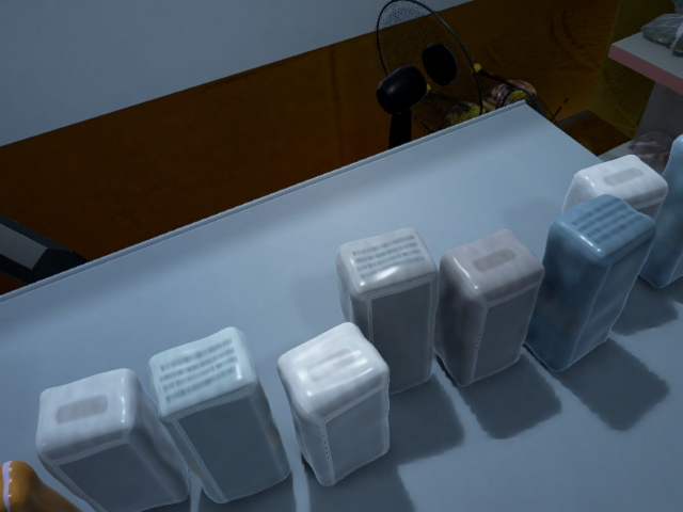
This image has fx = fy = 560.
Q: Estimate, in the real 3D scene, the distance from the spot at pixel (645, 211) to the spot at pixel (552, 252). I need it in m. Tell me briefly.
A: About 0.122 metres.
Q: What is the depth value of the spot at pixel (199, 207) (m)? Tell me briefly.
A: Close to 2.333 metres.
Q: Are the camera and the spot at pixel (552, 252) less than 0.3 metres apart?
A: No.
